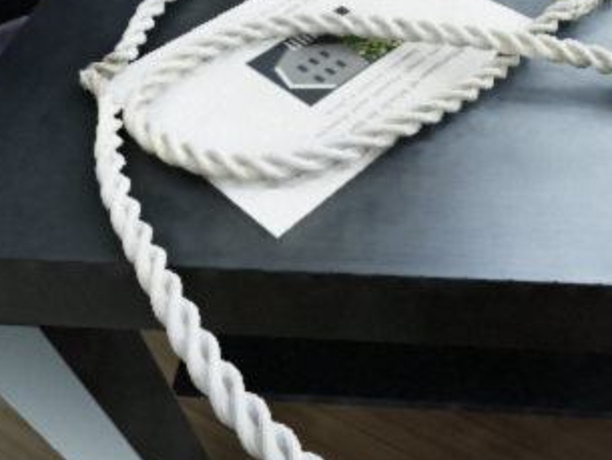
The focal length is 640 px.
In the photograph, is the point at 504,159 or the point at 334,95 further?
the point at 334,95

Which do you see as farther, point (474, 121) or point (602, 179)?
point (474, 121)

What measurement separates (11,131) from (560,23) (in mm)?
263

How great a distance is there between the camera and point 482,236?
0.232 metres

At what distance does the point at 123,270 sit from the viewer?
243 mm

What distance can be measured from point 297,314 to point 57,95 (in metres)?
0.151

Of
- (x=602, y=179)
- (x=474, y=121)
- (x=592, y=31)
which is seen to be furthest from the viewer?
(x=592, y=31)

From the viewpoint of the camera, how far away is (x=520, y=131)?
0.856ft

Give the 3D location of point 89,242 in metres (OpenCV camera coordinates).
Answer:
(-0.078, 0.003, 0.247)

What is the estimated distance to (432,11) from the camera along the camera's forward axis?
1.024ft

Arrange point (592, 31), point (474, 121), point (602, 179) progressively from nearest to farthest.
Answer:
point (602, 179) → point (474, 121) → point (592, 31)

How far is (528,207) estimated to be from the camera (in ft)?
0.780

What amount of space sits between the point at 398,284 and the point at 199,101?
123 millimetres

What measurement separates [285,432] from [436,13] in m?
0.214

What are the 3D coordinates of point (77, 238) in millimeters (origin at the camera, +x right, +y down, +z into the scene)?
(-83, 1, 248)

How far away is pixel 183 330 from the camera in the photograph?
0.217m

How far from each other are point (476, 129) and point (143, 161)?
0.140 m

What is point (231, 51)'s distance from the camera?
304mm

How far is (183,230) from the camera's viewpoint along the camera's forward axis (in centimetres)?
24.6

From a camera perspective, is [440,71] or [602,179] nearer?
[602,179]

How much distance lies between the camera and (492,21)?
0.304 meters

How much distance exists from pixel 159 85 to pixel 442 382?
277 millimetres

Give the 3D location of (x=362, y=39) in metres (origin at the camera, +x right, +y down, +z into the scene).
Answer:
(0.027, -0.094, 0.302)
